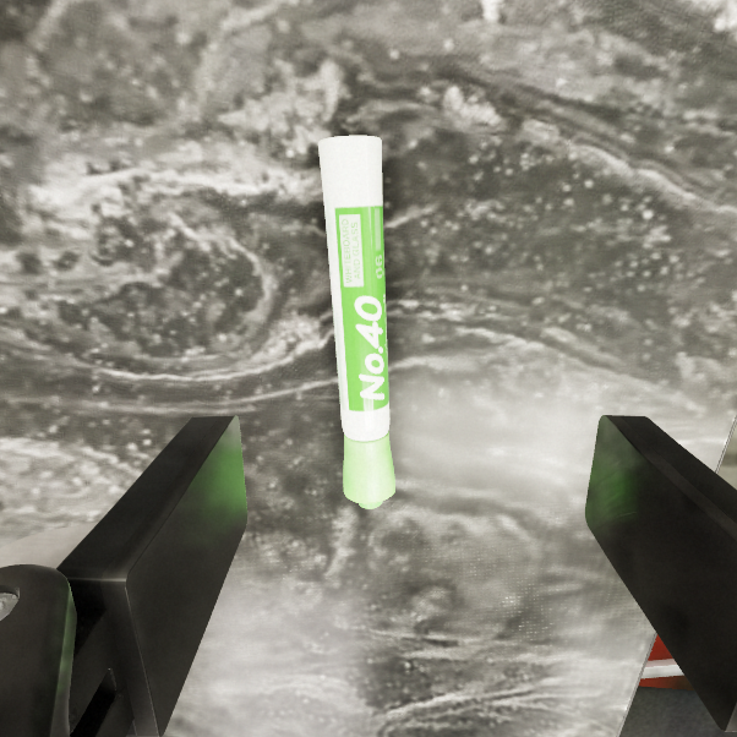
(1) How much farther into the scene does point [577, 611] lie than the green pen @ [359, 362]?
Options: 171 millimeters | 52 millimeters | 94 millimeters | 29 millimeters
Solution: 52 millimeters
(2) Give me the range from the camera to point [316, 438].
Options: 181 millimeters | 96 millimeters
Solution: 181 millimeters
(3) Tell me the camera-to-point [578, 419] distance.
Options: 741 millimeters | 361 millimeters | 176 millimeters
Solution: 176 millimeters
